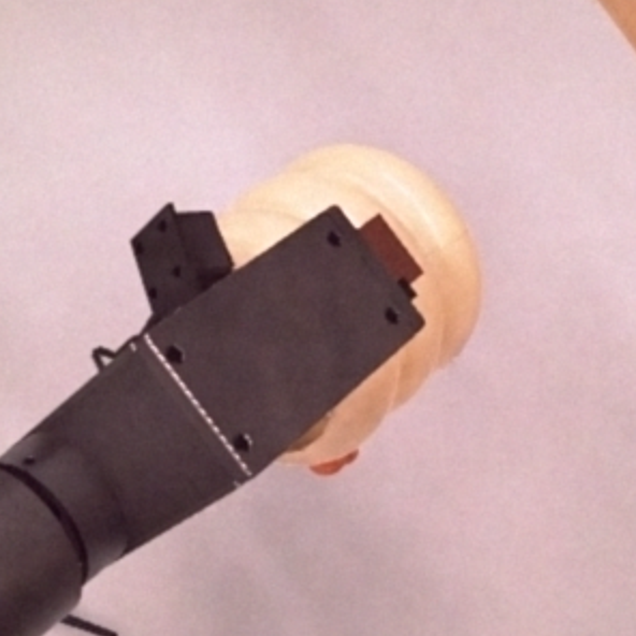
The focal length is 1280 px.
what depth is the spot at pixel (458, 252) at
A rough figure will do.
49 centimetres
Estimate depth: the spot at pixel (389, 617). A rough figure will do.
62 centimetres
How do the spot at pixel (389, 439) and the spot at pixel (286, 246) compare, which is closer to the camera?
The spot at pixel (286, 246)
